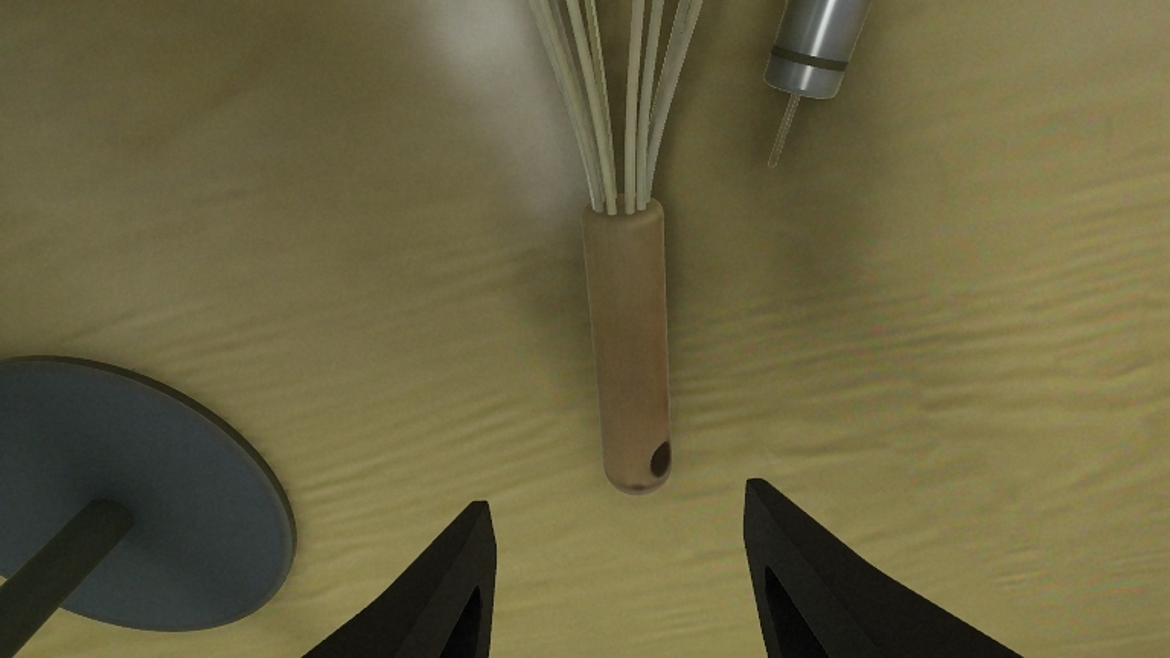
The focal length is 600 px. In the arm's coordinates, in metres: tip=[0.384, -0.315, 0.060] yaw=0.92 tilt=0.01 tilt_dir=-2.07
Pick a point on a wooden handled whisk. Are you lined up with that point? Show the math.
Wooden handled whisk: at (616, 313)
Where the gripper would land: (611, 343)
Gap right in the picture: about 0.002 m
Gap up in the picture: about 0.010 m
Picture right, in the arm's axes = (cos(yaw), sin(yaw)) = (cos(0.92), sin(0.92)) = (0.606, 0.796)
Picture up, in the arm's axes = (-sin(yaw), cos(yaw)) = (-0.796, 0.606)
Move = gap right * picture right + gap up * picture up = 0.002 * (0.606, 0.796) + 0.010 * (-0.796, 0.606) = (-0.007, 0.008) m
Goal = tip + move = (0.384, -0.315) + (-0.007, 0.008) = (0.377, -0.307) m
Distance to move = sqrt((-0.007)^2 + 0.008^2) = 0.011 m
Lined up (within 0.02 m)? 0.011 < 0.02, so yes
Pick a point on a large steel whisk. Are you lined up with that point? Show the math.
Large steel whisk: at (823, 38)
Where the gripper would land: (611, 343)
Gap right in the picture: about 0.054 m
Gap up in the picture: about 0.075 m
Picture right, in the arm's axes = (cos(yaw), sin(yaw)) = (cos(0.92), sin(0.92)) = (0.606, 0.796)
Picture up, in the arm's axes = (-sin(yaw), cos(yaw)) = (-0.796, 0.606)
Move = gap right * picture right + gap up * picture up = 0.054 * (0.606, 0.796) + 0.075 * (-0.796, 0.606) = (-0.027, 0.088) m
Goal = tip + move = (0.384, -0.315) + (-0.027, 0.088) = (0.357, -0.227) m
Distance to move = sqrt((-0.027)^2 + 0.088^2) = 0.092 m
Lined up (within 0.02 m)? 0.092 >= 0.02, so no
